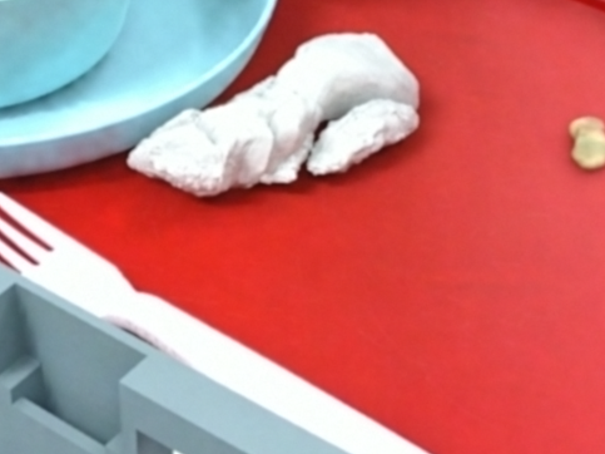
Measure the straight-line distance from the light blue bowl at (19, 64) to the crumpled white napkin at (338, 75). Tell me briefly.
3.6 inches

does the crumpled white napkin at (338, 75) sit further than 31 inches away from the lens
nope

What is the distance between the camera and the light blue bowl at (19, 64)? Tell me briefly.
It's 18.1 inches away.

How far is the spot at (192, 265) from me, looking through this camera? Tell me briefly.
17.1 inches from the camera.

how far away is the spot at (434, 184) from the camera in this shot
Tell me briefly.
About 18.3 inches.

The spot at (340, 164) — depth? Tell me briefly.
Roughly 17.9 inches from the viewpoint.

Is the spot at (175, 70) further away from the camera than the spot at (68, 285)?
yep

